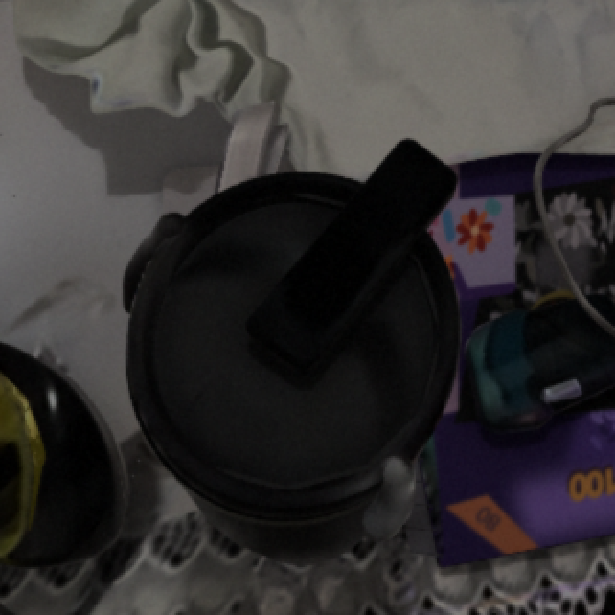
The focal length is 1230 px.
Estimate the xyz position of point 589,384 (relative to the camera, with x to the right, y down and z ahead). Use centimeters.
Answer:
(12.2, 3.3, 53.7)

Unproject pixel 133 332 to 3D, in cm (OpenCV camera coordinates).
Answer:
(-4.7, 0.7, 33.1)

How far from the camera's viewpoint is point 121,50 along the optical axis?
1.789 feet

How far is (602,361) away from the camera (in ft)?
1.767

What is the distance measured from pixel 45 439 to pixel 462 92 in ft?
0.841

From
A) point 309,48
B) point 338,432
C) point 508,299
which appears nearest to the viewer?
point 338,432

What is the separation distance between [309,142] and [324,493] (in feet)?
0.924

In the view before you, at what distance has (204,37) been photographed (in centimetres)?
58.4

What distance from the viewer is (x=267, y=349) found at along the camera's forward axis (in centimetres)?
32.9

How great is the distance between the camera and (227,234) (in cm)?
34.7

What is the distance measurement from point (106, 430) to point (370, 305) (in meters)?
0.234

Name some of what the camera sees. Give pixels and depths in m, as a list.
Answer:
- dark teal gadget (552,364): 0.538 m
- black power hub (43,483): 0.497 m

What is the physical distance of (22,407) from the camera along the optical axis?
20.00 inches

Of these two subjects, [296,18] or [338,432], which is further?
[296,18]

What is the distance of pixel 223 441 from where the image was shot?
33.0cm

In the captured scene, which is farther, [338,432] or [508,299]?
[508,299]

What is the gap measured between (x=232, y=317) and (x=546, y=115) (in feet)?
0.970

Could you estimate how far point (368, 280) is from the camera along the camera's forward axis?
331 millimetres
